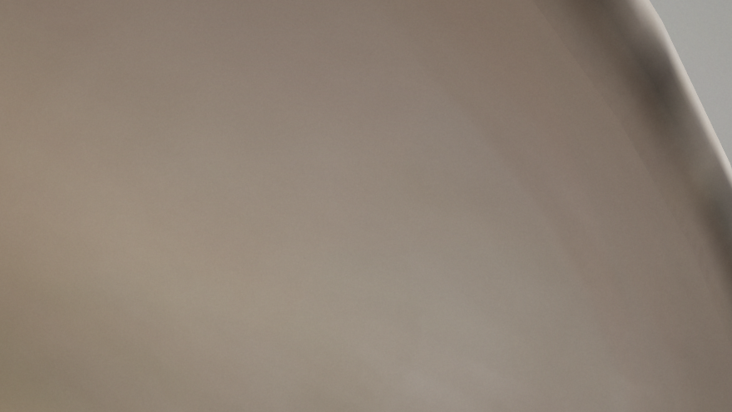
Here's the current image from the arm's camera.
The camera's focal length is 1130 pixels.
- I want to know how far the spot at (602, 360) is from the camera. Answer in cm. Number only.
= 8.8
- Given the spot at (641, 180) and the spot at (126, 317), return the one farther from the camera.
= spot at (126, 317)
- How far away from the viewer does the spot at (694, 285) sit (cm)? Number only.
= 6.9
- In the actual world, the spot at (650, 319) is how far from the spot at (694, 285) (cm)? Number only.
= 0.8
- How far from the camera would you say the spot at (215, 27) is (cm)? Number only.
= 7.0
